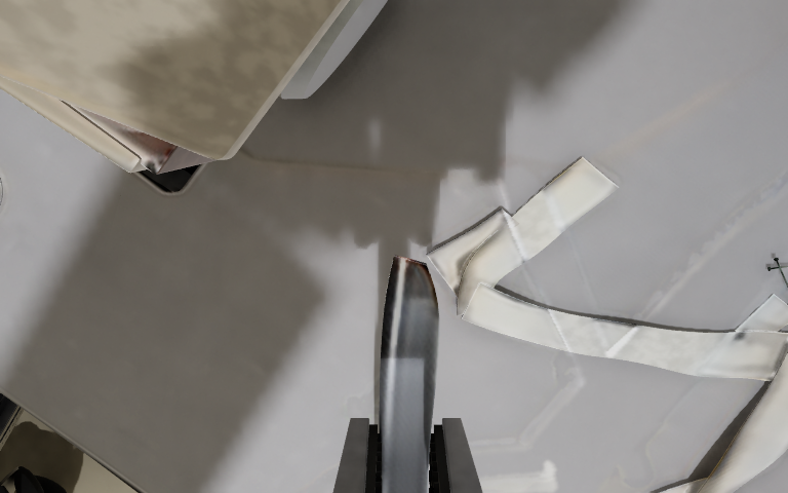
What is the separation between the fingertips and the narrow white strip at [744, 459]?
A. 10.5 cm
B. 17.0 cm
Answer: B
